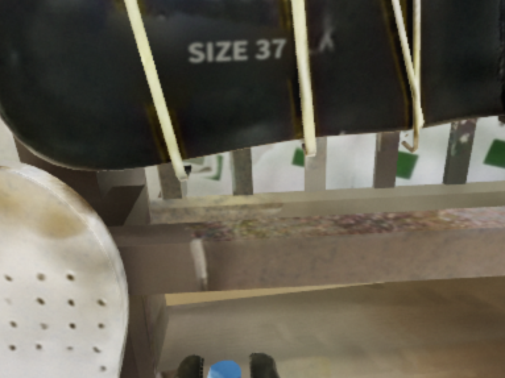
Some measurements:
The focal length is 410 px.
The gap from the gripper tips to the white insole at (x=63, y=324) is around 10.3 centimeters.
